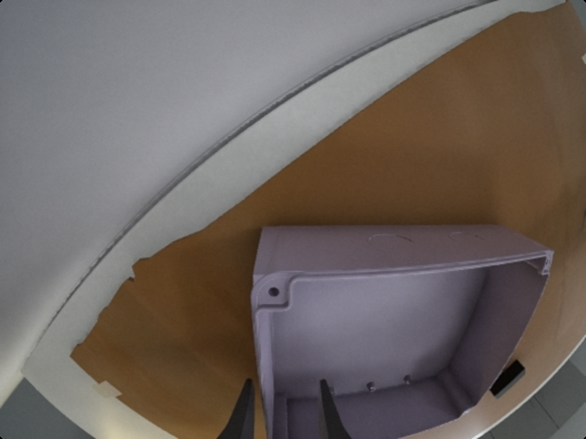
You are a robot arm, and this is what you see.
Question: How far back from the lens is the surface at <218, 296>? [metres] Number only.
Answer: 0.132

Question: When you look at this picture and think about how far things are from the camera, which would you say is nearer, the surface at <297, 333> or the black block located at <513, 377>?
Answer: surface at <297, 333>

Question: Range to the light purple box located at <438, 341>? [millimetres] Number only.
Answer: 150

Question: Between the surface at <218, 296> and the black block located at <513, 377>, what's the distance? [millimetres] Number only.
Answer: 335

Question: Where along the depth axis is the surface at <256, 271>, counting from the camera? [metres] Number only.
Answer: 0.076

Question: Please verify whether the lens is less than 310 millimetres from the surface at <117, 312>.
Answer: yes

